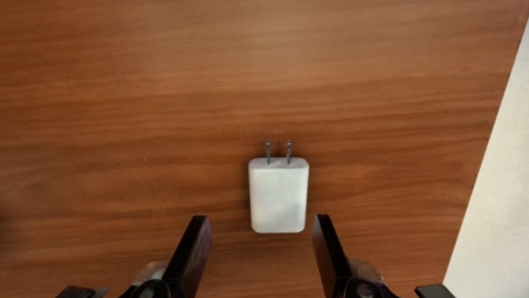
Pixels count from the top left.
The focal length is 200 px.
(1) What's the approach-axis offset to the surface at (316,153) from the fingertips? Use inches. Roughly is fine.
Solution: That'd be 2 inches.
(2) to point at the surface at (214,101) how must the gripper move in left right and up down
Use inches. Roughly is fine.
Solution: Move 1 inch left and 2 inches up to align with the surface at (214,101).
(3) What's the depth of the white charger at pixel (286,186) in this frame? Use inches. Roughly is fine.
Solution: 5 inches, roughly.
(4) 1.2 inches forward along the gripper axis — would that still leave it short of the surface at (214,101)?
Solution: yes
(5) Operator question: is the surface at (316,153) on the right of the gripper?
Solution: yes
